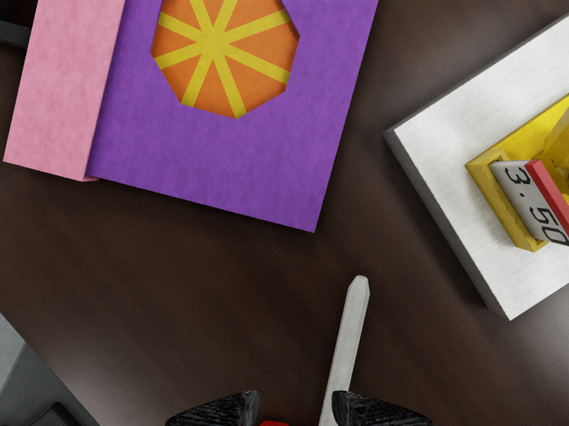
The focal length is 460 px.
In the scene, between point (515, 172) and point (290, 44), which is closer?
point (515, 172)

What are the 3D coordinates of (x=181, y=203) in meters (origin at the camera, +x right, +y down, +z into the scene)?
(-0.052, -0.005, 0.232)

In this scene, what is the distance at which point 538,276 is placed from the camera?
0.732 ft

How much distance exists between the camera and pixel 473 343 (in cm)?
24.8

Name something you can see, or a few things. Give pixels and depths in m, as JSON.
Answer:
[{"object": "stick", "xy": [355, 304], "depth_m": 0.219}, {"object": "plinth", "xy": [483, 95], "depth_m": 0.214}, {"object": "price tag", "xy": [535, 213], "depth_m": 0.192}]

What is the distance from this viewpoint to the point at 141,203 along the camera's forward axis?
23.1 centimetres

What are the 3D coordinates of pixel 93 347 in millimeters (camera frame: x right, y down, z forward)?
(-98, 69, 237)

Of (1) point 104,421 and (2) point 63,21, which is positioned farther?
(1) point 104,421

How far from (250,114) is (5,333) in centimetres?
118.7

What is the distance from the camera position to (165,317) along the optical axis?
237 millimetres

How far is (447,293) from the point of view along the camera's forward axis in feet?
0.802

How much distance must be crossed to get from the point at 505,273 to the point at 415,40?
12.4cm

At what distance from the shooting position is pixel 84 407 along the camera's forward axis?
0.239 m

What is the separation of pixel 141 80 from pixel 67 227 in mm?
83

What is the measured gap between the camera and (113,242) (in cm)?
23.2

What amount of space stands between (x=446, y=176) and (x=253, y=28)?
114mm

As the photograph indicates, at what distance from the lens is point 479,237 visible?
220 millimetres

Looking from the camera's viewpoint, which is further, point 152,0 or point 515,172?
point 152,0
